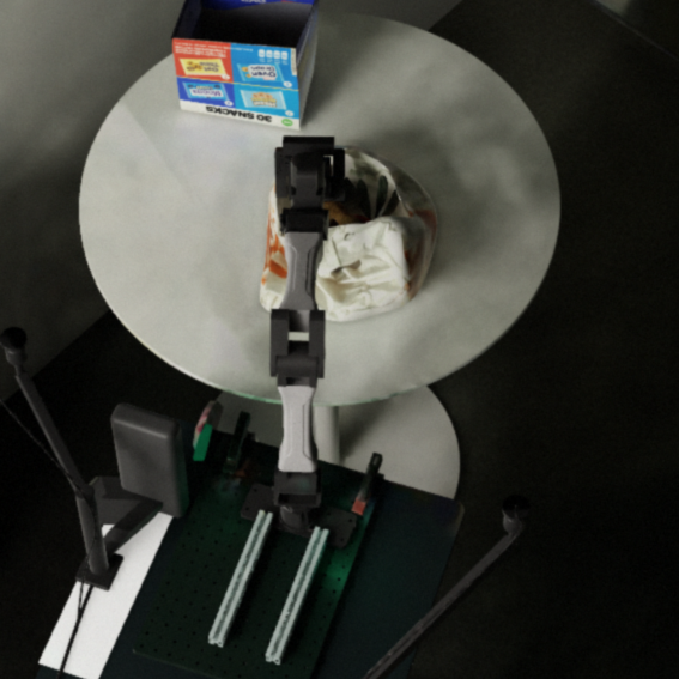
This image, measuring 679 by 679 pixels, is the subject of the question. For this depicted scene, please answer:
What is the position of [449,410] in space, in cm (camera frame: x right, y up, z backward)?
(25.5, -16.3, -552.0)

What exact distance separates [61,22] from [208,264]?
667 millimetres

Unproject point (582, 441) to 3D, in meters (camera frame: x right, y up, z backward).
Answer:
(0.558, -0.234, -5.473)

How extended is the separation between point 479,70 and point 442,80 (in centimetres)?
7.9

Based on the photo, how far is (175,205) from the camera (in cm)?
452.4

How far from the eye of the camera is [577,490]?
540.4 cm

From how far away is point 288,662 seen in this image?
13.450 feet

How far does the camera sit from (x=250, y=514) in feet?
13.916

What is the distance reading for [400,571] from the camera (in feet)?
13.798

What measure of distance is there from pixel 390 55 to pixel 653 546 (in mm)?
1334

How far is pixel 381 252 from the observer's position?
432.3cm

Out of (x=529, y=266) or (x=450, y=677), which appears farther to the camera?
(x=450, y=677)

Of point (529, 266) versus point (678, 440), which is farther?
point (678, 440)

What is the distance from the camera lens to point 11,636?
5.224 meters

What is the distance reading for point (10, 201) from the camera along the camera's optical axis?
5031mm

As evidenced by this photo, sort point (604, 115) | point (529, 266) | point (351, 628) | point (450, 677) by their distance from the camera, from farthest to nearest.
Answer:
point (604, 115) > point (450, 677) > point (529, 266) > point (351, 628)

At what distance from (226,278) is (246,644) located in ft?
2.342

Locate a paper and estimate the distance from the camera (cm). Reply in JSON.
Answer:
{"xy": [86, 647], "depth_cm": 413.0}
